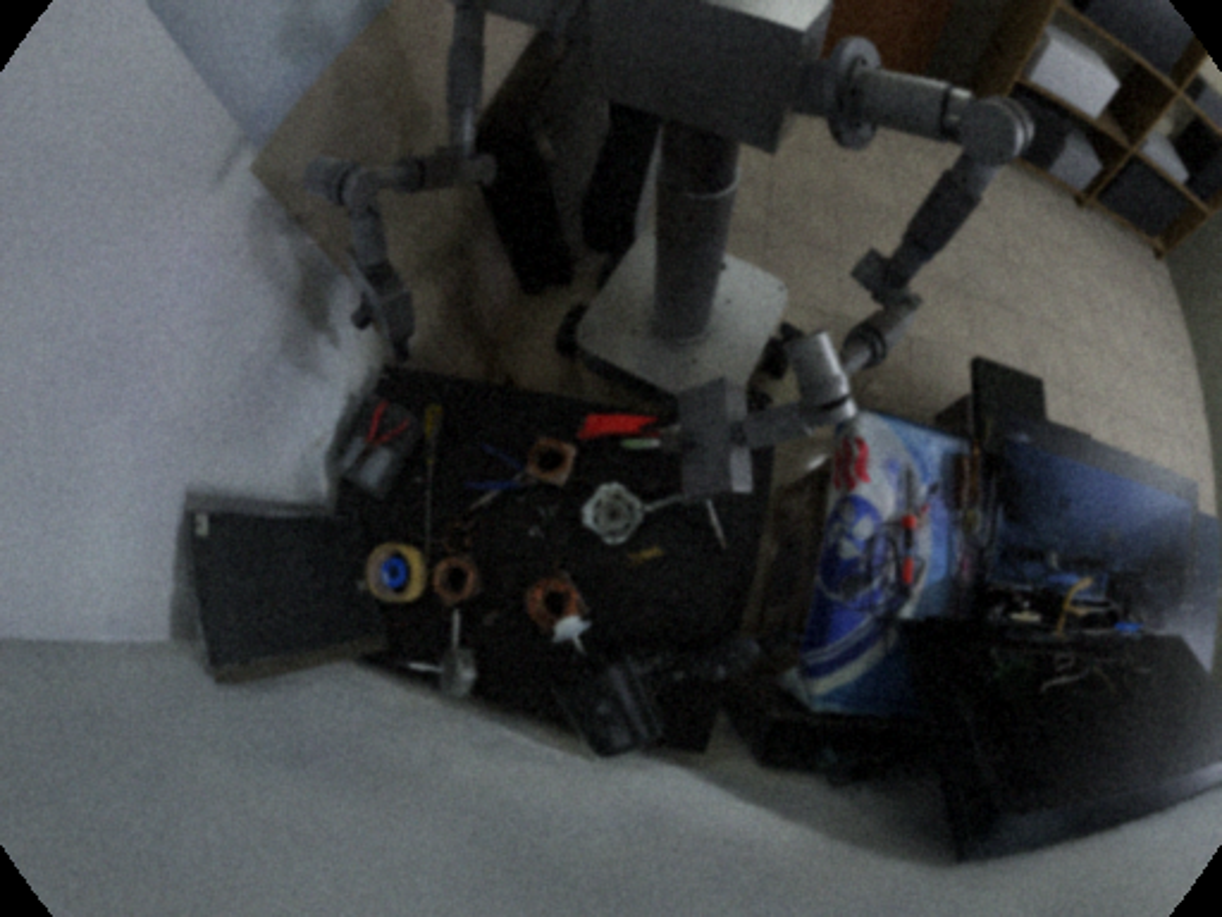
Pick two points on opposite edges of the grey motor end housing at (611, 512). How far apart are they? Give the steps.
Real span ≈ 8.4 cm
Edges: (595, 532), (629, 492)
Span in the image = sqrt((629 - 595)^2 + (532 - 492)^2) = 52 px
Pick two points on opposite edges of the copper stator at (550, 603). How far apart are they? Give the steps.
Real span ≈ 8.2 cm
Edges: (530, 615), (577, 589)
Span in the image = sqrt((577 - 530)^2 + (615 - 589)^2) = 54 px
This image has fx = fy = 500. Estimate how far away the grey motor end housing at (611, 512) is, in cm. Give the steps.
Distance = focal length * real span / span in the image = 500 * 8.4 / 52 = 80.8 cm
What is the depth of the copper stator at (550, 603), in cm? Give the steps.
Distance = focal length * real span / span in the image = 500 * 8.2 / 54 = 75.9 cm
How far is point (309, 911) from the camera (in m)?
0.186
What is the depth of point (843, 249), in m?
1.703
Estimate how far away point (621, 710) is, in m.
0.632
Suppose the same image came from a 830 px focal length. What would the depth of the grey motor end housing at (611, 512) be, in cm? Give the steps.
Distance = focal length * real span / span in the image = 830 * 8.4 / 52 = 134.1 cm
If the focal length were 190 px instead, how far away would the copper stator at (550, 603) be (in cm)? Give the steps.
Distance = focal length * real span / span in the image = 190 * 8.2 / 54 = 28.9 cm
